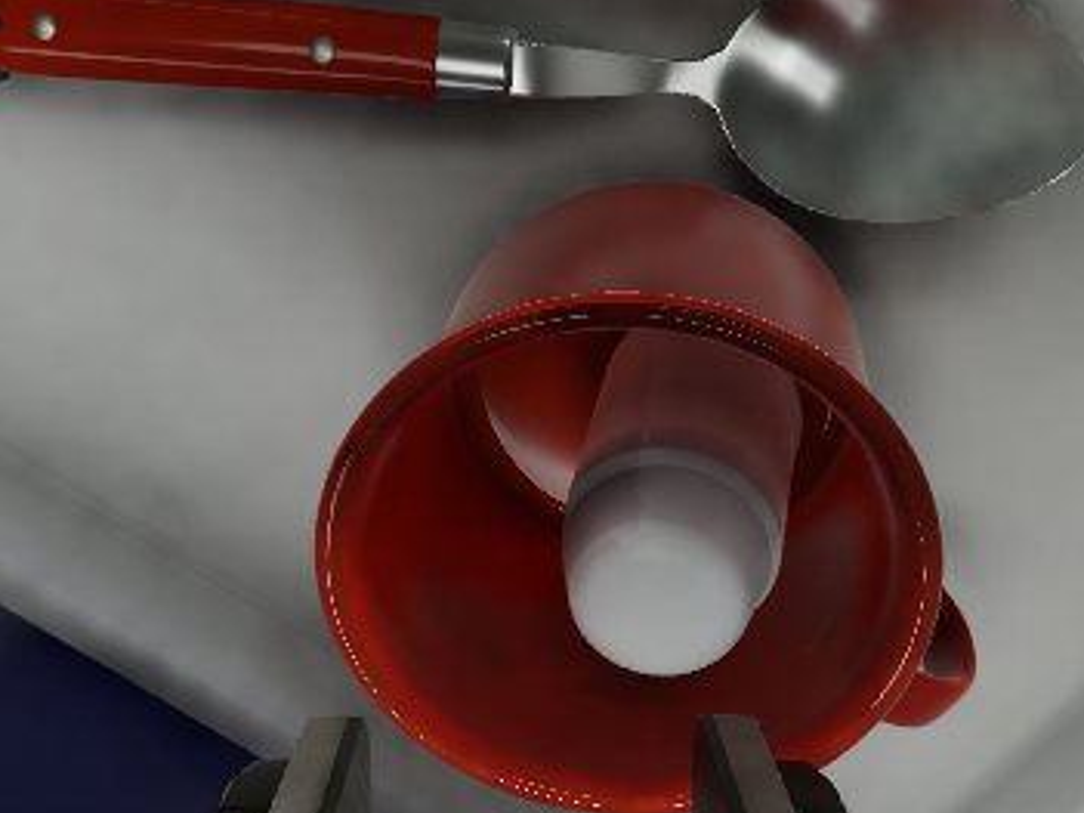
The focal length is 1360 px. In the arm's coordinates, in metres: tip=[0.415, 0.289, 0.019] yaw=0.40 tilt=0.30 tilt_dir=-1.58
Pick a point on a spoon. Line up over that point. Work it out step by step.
Spoon: pixel (943, 115)
Spot straight below the gripper: (584, 497)
Gap right in the picture ≈ 0.055 m
Gap up in the picture ≈ 0.053 m
Picture right, in the arm's axes = (cos(yaw), sin(yaw)) = (cos(0.40), sin(0.40)) = (0.921, 0.389)
Picture up, in the arm's axes = (-sin(yaw), cos(yaw)) = (-0.389, 0.921)
Move = gap right · picture right + gap up · picture up = 0.055 · (0.921, 0.389) + 0.053 · (-0.389, 0.921) = (0.030, 0.070) m
New position = tip + move = (0.415, 0.289) + (0.030, 0.070) = (0.445, 0.359) m
Length of the move = √(0.030² + 0.070²) = 0.076 m
Lined up before the move (within 0.02 m)? 0.076 ≥ 0.02, so no
